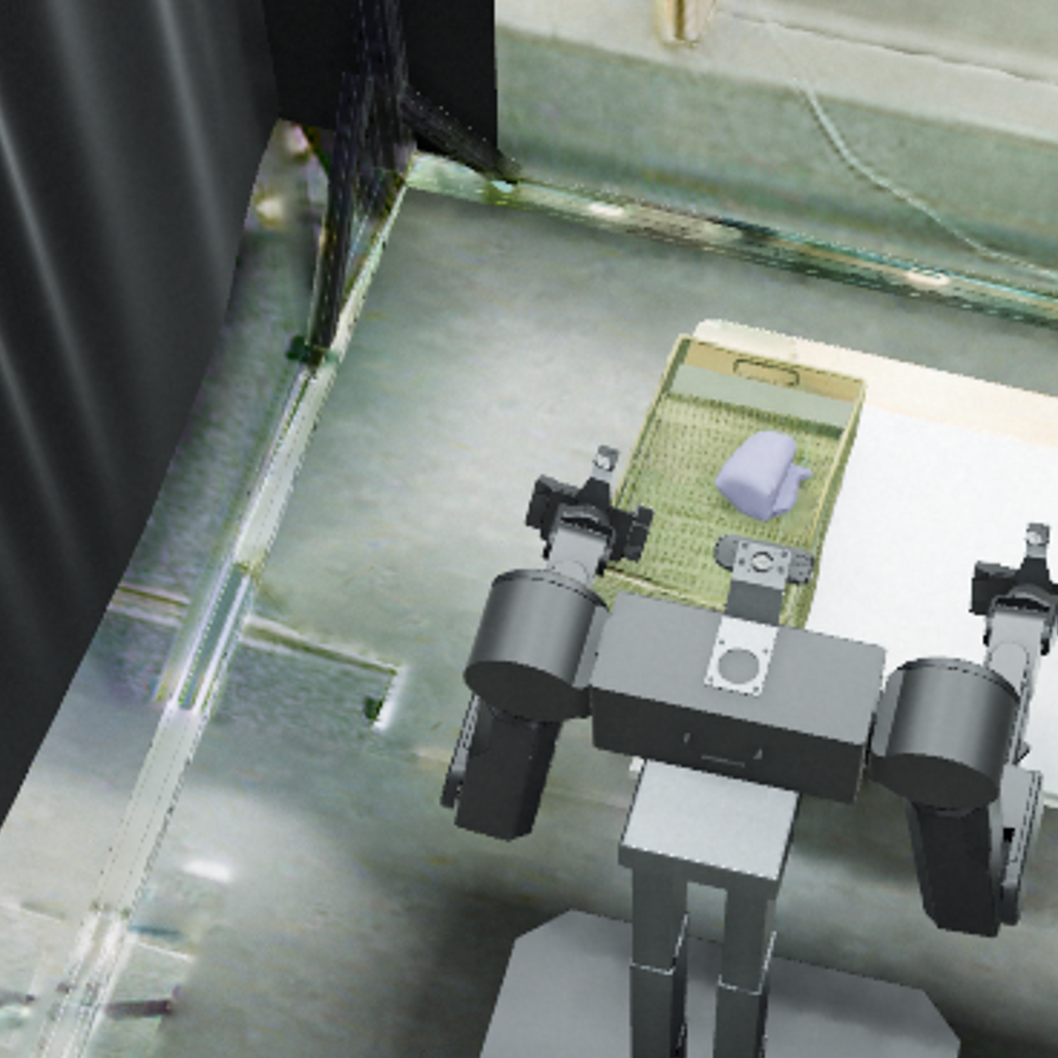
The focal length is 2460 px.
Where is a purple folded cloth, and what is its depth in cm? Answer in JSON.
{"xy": [746, 475], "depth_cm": 312.8}
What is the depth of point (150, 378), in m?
3.766
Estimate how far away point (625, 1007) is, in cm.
323.3
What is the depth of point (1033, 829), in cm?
263.9
